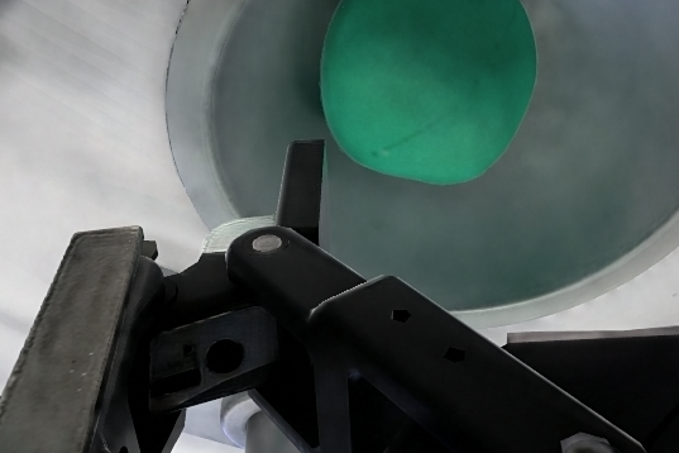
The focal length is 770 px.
How far in the gripper's pointing direction does pixel (446,195) lie beyond the fingertips (cm)?
9.2 cm.
How far should I advance the hand so its fingertips are level with pixel (254,47) (cm)?
6.7 cm.
Does the end effector need a leftward or rightward shift to align with pixel (254,47)?
Left.
In the camera's picture, would you move the gripper up or down to point at pixel (446,195)?
Down.
What up/down adjustment of the end effector, in its own frame, centers it on pixel (254,47) (cm)?
0.3 cm up.
